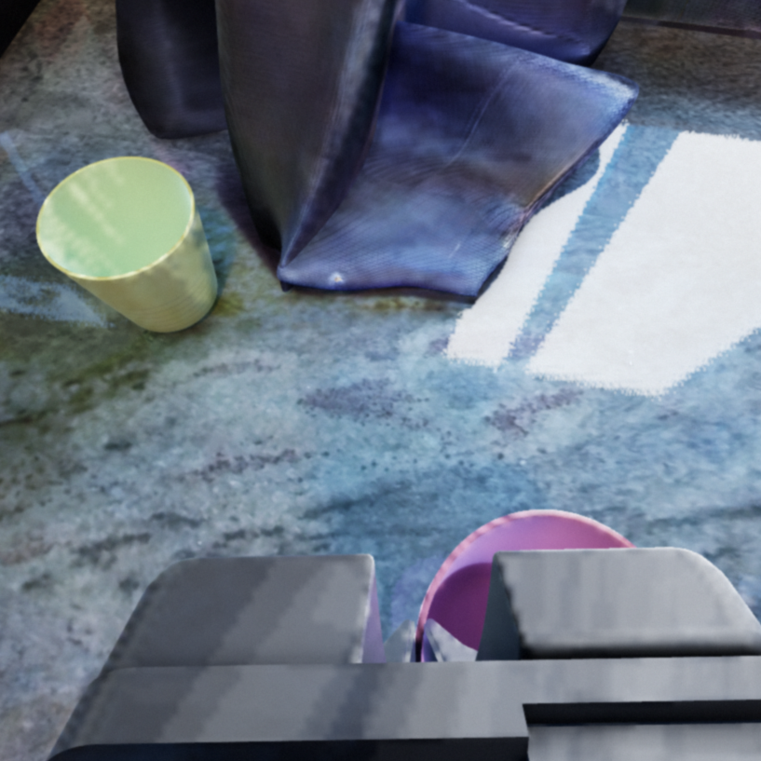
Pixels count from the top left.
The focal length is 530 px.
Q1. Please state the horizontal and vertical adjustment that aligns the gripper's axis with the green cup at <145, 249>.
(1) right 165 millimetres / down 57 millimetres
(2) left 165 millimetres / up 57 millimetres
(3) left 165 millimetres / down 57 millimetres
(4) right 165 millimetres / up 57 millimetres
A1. (2) left 165 millimetres / up 57 millimetres

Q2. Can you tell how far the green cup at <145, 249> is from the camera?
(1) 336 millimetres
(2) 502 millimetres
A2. (1) 336 millimetres

